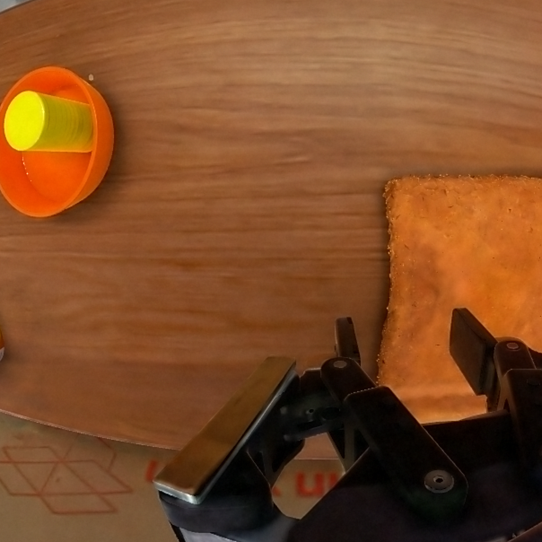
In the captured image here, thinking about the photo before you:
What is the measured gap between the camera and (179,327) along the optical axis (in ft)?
0.801

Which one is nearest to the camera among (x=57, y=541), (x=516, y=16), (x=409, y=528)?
(x=409, y=528)

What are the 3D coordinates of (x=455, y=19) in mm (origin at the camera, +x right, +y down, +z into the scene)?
(105, -146, 173)

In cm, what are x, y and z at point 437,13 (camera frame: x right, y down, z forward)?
(9.4, -14.9, 17.4)

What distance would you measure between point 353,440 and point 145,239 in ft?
0.595

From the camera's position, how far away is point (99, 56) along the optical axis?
0.204 metres

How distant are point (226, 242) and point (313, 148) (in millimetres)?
73

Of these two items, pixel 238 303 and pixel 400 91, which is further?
pixel 238 303

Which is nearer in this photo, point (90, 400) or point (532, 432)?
point (532, 432)

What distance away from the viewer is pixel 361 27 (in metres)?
0.183

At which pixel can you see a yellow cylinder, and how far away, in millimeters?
(27, 110), 152 millimeters

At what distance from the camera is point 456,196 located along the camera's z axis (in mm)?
195

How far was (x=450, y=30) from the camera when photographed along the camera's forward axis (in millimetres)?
176

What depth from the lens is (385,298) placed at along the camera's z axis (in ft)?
0.732

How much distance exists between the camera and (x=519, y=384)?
0.082m

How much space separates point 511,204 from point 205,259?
0.183m

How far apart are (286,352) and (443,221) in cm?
12.3

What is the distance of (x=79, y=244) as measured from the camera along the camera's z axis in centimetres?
23.8
